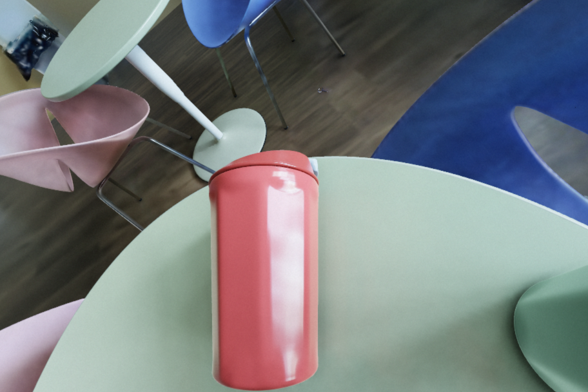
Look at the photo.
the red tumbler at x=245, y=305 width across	0.07 metres
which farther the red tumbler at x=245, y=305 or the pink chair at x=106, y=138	the pink chair
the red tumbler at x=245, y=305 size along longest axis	0.12 metres
